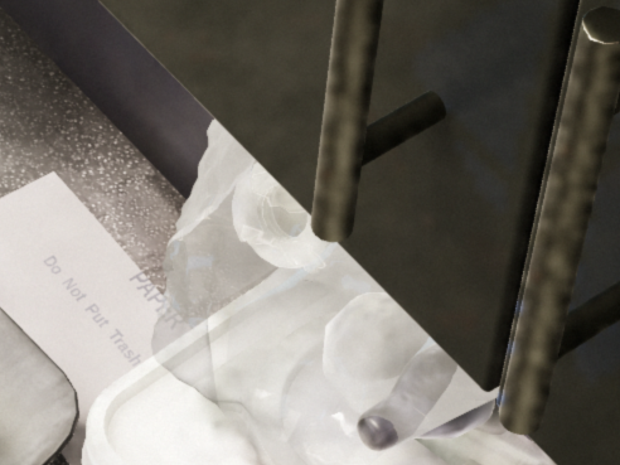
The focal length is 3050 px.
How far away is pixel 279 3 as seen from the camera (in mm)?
887

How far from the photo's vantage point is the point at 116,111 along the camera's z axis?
180.1 cm

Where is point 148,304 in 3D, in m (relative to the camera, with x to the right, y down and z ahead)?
(-0.092, 0.041, 1.728)

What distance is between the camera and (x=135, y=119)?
1785mm

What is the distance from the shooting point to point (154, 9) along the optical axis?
0.95 metres

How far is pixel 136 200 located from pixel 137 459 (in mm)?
423

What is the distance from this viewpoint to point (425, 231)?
2.891ft

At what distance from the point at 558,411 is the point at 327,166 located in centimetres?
10.5

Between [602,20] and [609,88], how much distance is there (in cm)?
1.7

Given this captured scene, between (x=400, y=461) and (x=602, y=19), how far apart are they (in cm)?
69.6

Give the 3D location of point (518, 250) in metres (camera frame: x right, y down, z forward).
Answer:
(0.058, 0.005, 0.846)

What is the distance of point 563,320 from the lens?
0.77 meters

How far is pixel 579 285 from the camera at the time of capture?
0.83 metres

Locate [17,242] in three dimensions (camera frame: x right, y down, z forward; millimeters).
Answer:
(-168, 6, 1749)

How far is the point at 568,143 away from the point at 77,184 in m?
1.08

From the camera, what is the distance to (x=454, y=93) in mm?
831

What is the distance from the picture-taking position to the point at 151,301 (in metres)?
1.73

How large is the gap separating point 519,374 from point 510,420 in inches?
0.80
